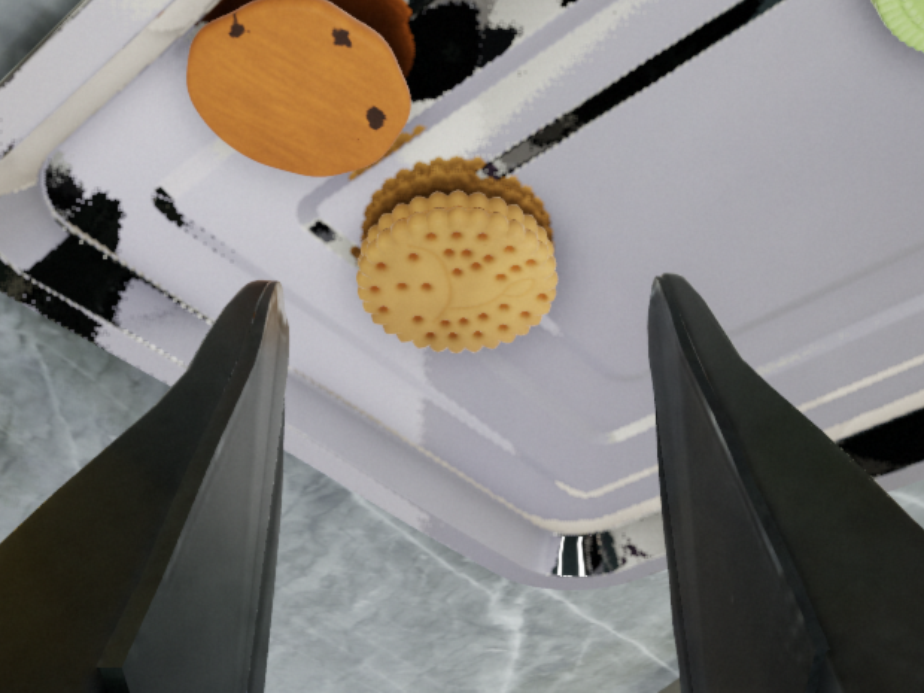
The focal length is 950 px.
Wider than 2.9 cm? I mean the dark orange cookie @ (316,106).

Yes

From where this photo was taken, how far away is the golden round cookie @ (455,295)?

22.7 cm

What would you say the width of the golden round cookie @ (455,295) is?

4.6 cm

